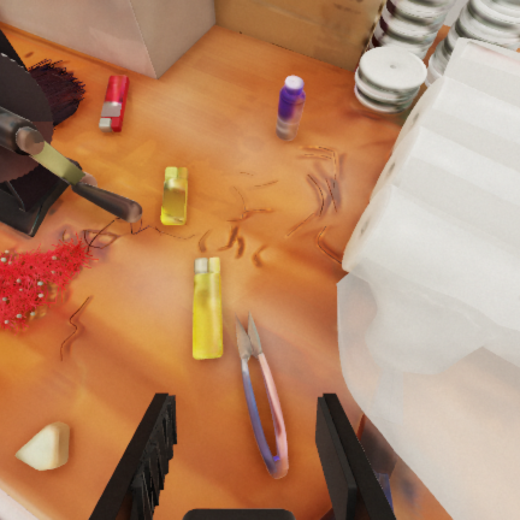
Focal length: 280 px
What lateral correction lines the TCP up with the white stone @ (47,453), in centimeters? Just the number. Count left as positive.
12.0
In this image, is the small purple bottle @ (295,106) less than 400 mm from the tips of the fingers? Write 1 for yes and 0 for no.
1
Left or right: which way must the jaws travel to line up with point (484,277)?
right
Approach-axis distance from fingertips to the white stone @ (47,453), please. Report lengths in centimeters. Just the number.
1.8
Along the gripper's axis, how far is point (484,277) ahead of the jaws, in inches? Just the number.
1.3
